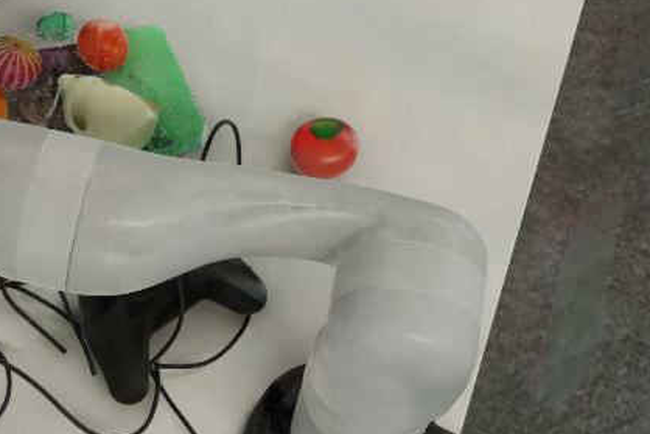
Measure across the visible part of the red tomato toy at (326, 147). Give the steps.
Real size: about 6.0 cm
Endpoints: (290, 142), (357, 153)
Apparent size = sqrt((357 - 290)^2 + (153 - 142)^2) = 68 px
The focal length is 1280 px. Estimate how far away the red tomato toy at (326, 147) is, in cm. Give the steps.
Distance = focal length * real size / apparent size = 1280 * 6.0 / 68 = 112.9 cm
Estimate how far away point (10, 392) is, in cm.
102.0
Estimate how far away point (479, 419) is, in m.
1.83
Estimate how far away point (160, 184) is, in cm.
72.5
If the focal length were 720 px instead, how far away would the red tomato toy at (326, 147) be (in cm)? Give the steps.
Distance = focal length * real size / apparent size = 720 * 6.0 / 68 = 63.5 cm
